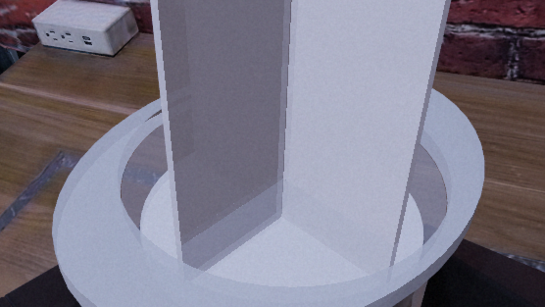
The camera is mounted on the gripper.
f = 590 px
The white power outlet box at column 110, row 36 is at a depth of 33.0 inches.
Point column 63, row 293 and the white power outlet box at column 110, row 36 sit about 32.0 inches from each other.
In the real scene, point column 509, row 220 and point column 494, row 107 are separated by 6.6 inches, point to point.
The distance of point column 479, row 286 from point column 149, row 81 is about 29.7 inches.
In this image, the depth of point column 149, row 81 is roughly 31.5 inches.
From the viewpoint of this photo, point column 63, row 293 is 2.9 inches away.
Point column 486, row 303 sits 3.2 inches from the camera.
